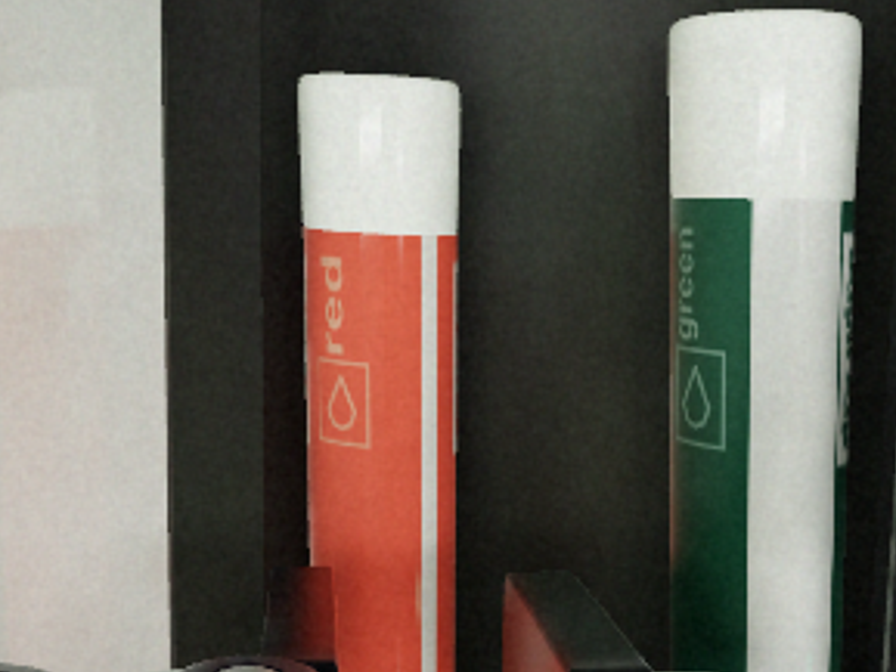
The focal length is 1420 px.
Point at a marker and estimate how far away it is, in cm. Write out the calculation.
Location: (739, 394)
Endpoints: (670, 370), (849, 370)
Apparent size = 849 - 670 = 179 px
True size: about 1.6 cm
Distance from the camera = focal length * true size / apparent size = 1420 * 1.6 / 179 = 12.7 cm
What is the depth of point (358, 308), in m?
0.15
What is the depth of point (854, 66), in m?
0.13
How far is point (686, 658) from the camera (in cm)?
13.9
